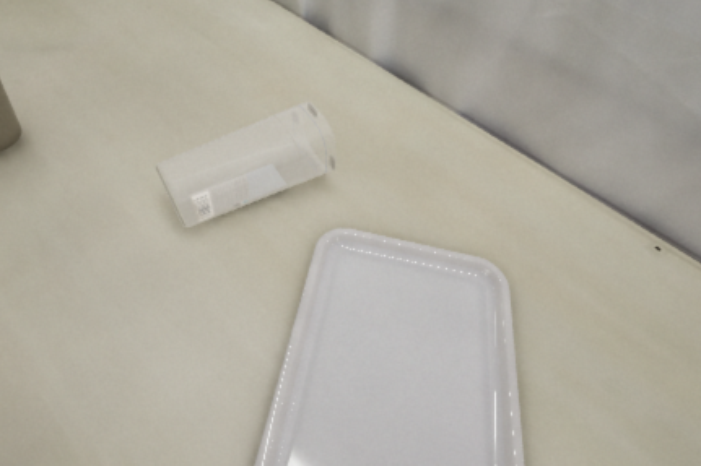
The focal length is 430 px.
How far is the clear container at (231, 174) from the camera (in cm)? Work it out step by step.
Actual size: about 16.7 cm
Opposite edges: (169, 198), (331, 131)
Size in pixels = sqrt((331 - 169)^2 + (198 - 131)^2) = 175 px
Distance = focal length * actual size / size in pixels = 430 * 16.7 / 175 = 41.0 cm
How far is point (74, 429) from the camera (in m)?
0.306
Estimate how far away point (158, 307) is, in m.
0.372
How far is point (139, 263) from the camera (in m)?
0.397
